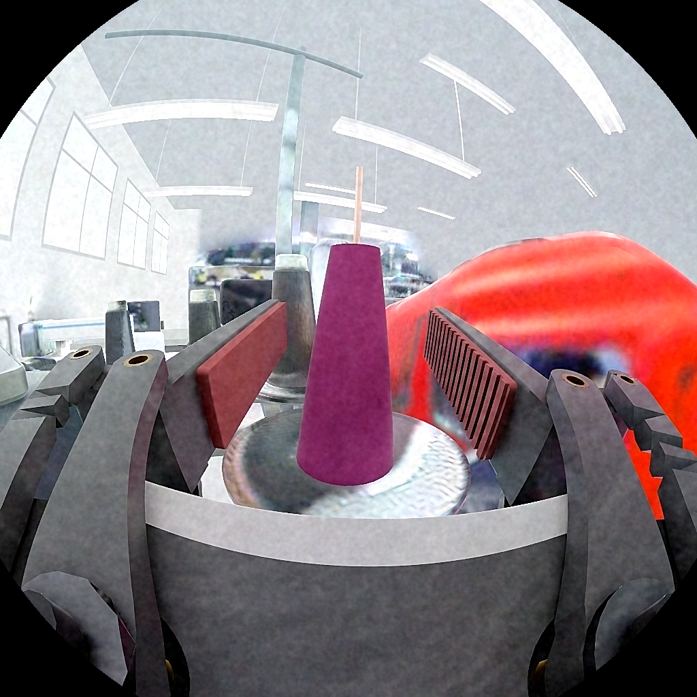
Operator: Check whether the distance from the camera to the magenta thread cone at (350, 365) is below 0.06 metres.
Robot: No.
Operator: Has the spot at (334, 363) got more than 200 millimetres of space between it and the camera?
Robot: No.
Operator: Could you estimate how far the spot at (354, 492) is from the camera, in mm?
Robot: About 109 millimetres from the camera.
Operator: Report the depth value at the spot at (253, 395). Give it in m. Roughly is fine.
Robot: 0.08 metres.
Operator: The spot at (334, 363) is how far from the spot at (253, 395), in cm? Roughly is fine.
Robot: It's about 4 centimetres.
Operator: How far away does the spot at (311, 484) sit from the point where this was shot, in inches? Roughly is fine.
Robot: The camera is 4 inches from the spot at (311, 484).
